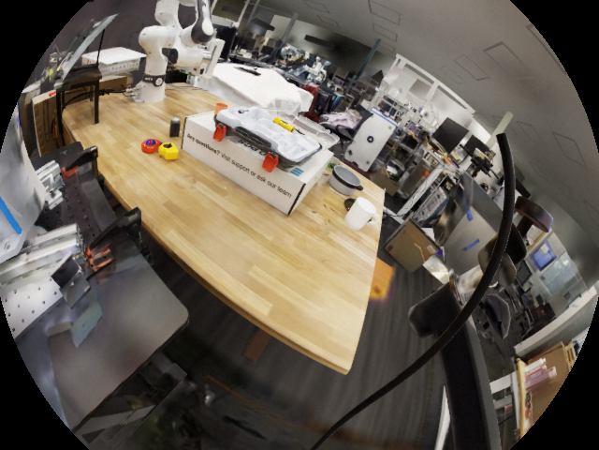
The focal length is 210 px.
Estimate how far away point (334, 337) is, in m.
0.379
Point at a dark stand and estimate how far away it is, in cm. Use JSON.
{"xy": [95, 103], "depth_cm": 43.2}
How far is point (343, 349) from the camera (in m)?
0.365
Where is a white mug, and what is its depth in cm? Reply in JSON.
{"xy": [357, 209], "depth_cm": 62.5}
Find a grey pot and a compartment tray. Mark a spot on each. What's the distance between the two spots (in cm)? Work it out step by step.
Grey pot: at (343, 175), depth ≈ 86.1 cm
Compartment tray: at (262, 122), depth ≈ 58.7 cm
Difference across the image ≈ 31.3 cm
Depth difference = 86.1 − 58.7 = 27.4 cm
Distance = √(difference across the image² + depth difference²) = √(31.3² + 27.4²) = 41.6 cm
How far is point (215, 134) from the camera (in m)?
0.494
